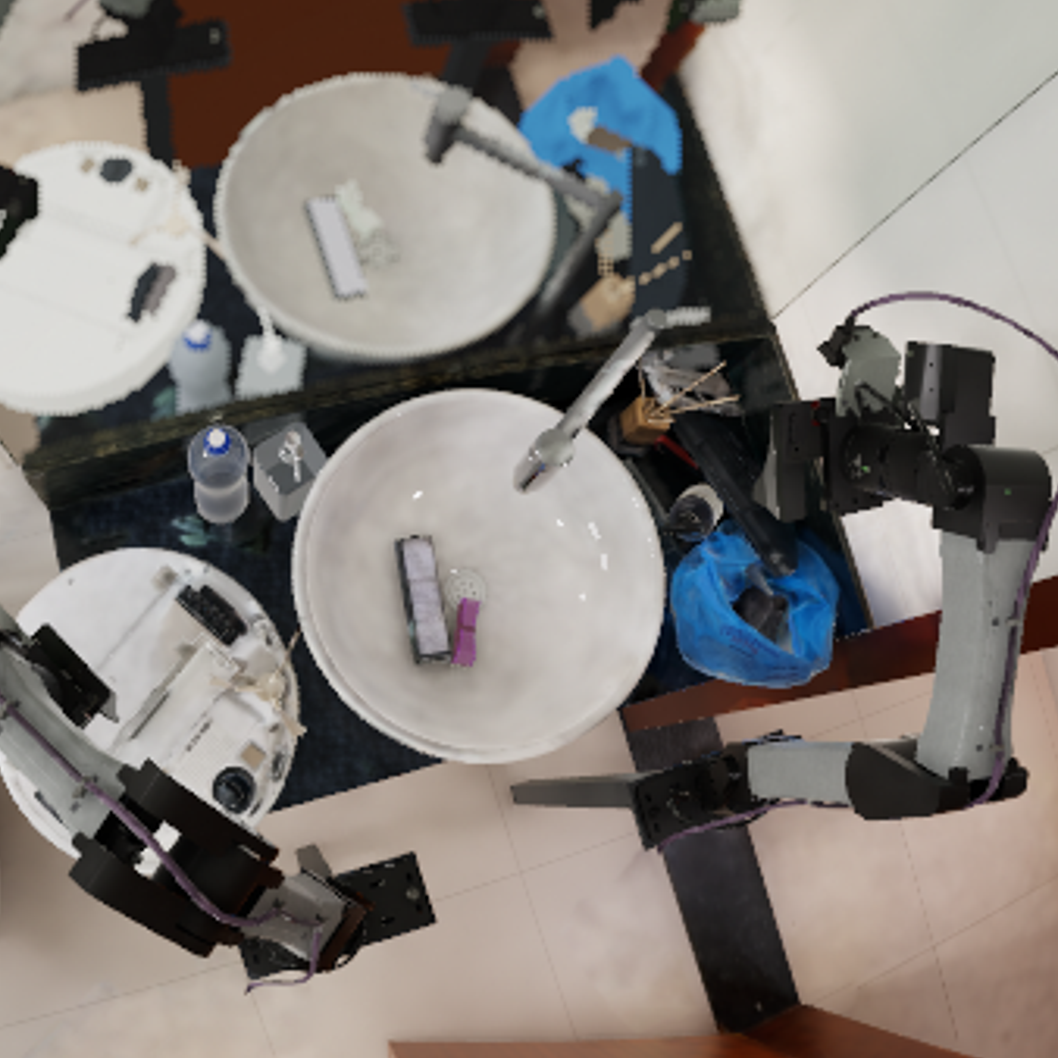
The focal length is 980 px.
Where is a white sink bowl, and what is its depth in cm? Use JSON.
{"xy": [539, 618], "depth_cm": 118.5}
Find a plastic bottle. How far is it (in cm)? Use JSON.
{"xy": [223, 483], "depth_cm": 92.5}
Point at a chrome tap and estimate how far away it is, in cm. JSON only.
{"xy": [593, 395], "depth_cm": 89.4}
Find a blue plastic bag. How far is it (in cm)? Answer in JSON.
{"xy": [806, 602], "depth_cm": 124.6}
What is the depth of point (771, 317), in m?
1.24
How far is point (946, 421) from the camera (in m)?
0.68
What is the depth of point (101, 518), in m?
1.03
